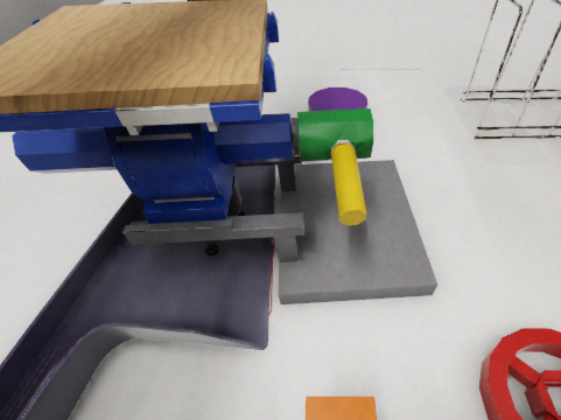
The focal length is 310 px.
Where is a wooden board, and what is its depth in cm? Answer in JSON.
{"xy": [145, 51], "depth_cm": 12.2}
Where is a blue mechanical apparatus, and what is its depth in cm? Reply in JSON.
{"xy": [202, 174], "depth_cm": 15.4}
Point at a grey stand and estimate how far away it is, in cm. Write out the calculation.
Pixel: (359, 257)
Edge pixels: (129, 240), (416, 222)
Size in the image = √((416 − 129)² + (240 − 222)²) = 288 px
True size ≈ 18.4 cm
Distance from the camera = focal length × true size / size in the image = 310 × 18.4 / 288 = 19.8 cm
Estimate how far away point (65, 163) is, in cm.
16.6
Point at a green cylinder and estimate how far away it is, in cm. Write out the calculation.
Pixel: (320, 138)
Edge pixels: (298, 136), (373, 132)
Size in the image = √((373 − 298)² + (136 − 132)²) = 75 px
True size ≈ 4.1 cm
Distance from the camera = focal length × true size / size in the image = 310 × 4.1 / 75 = 16.9 cm
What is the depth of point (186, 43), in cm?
12.7
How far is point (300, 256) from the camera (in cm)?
20.2
